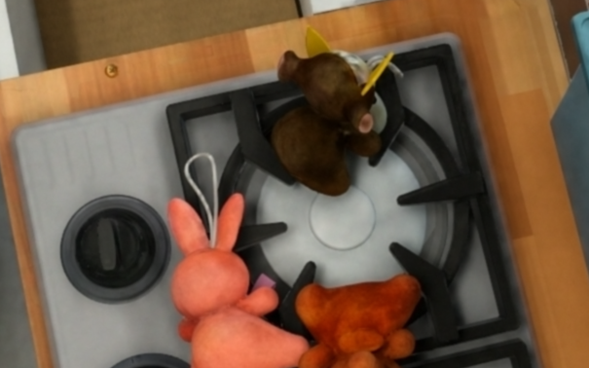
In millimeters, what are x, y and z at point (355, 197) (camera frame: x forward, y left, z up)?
(450, -28, -6)

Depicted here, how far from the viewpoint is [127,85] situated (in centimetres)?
48.2

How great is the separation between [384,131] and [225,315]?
0.110 metres

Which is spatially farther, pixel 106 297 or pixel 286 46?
pixel 286 46

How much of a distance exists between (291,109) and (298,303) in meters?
0.092

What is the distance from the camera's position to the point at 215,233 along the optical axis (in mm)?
429

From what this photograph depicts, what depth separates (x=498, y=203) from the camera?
46.2 cm

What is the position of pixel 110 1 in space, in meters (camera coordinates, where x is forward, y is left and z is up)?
(0.577, 0.107, 0.106)

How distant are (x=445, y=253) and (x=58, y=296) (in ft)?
0.589

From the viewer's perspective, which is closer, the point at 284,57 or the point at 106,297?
the point at 284,57

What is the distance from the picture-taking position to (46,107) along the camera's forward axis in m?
0.481

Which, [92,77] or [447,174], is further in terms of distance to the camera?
[92,77]

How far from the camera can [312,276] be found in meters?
0.434

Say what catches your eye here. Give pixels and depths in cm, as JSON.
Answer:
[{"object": "brown plush toy", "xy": [316, 164], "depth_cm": 42.2}, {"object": "pink plush toy", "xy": [222, 329], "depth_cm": 40.3}, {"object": "dark orange plush toy", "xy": [381, 311], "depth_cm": 40.5}]

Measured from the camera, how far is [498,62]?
18.99 inches

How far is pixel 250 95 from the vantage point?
1.462ft

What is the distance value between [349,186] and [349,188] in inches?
0.43

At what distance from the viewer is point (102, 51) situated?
1.872 feet
